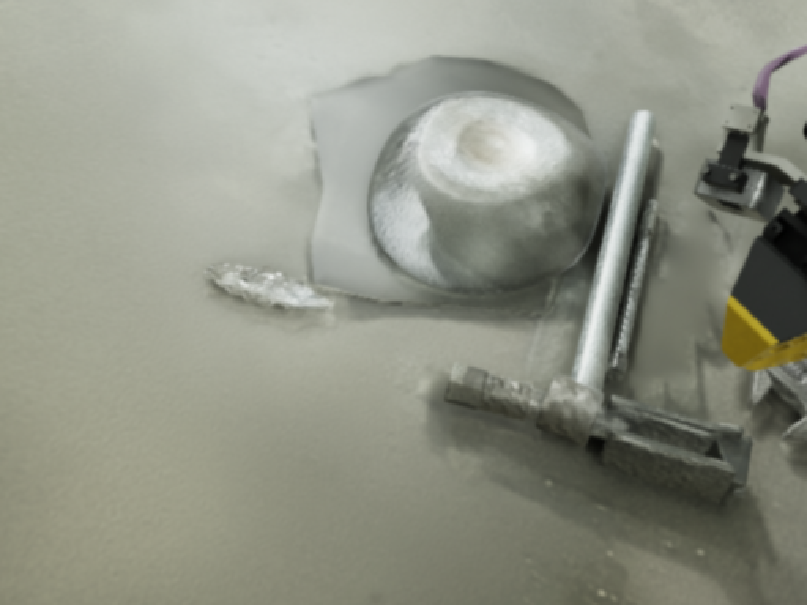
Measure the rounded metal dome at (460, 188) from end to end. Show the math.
True size ≈ 18.9 cm
Edge pixels: (373, 167), (597, 223)
Apparent size = sqrt((597 - 373)^2 + (223 - 167)^2) = 231 px
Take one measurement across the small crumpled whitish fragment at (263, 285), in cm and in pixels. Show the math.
True size ≈ 10.2 cm
Edge pixels: (205, 271), (333, 303)
Apparent size = sqrt((333 - 205)^2 + (303 - 271)^2) = 132 px
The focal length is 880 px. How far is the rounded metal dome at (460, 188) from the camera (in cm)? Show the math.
Distance from the camera = focal length * true size / apparent size = 880 * 18.9 / 231 = 72.0 cm
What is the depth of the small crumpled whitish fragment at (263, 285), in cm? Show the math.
Distance from the camera = focal length * true size / apparent size = 880 * 10.2 / 132 = 68.0 cm
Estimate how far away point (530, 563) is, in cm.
53.4
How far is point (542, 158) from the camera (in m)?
0.729
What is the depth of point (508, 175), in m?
0.710
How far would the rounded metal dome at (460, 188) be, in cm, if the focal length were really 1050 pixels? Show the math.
Distance from the camera = focal length * true size / apparent size = 1050 * 18.9 / 231 = 85.9 cm
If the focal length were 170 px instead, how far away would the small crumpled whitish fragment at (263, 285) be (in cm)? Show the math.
Distance from the camera = focal length * true size / apparent size = 170 * 10.2 / 132 = 13.1 cm
